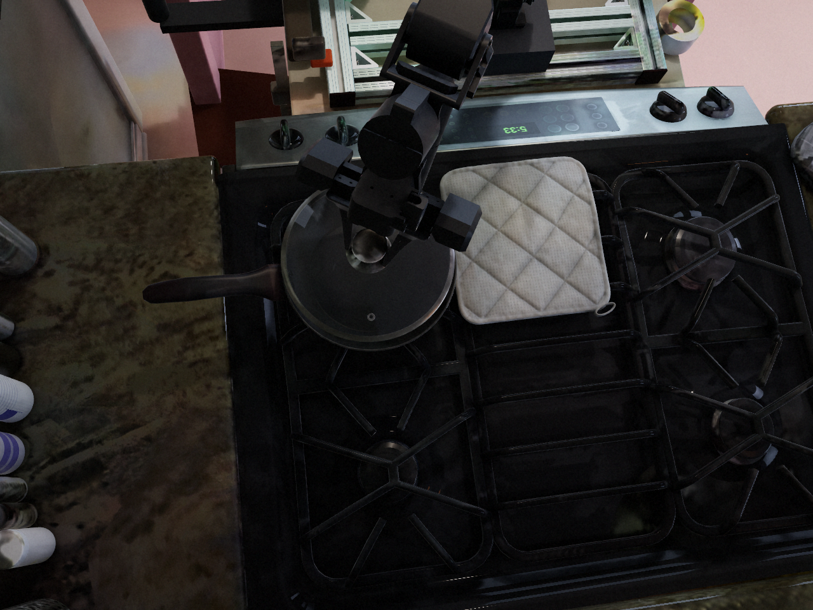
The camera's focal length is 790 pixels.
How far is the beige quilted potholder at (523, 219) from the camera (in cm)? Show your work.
Physical span ≈ 20.3 cm
Edge pixels: (514, 161), (538, 317)
Apparent span = √((538 − 514)² + (317 − 161)²) = 158 px
Distance = focal length × physical span ÷ apparent span = 790 × 20.3 ÷ 158 = 101.5 cm
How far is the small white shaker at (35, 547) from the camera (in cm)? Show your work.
Physical span ≈ 3.9 cm
Edge pixels: (35, 527), (35, 563)
Apparent span = 563 − 527 = 36 px
Distance = focal length × physical span ÷ apparent span = 790 × 3.9 ÷ 36 = 85.6 cm
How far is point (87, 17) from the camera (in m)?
1.590
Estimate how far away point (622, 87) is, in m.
1.217
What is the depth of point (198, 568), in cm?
91.0
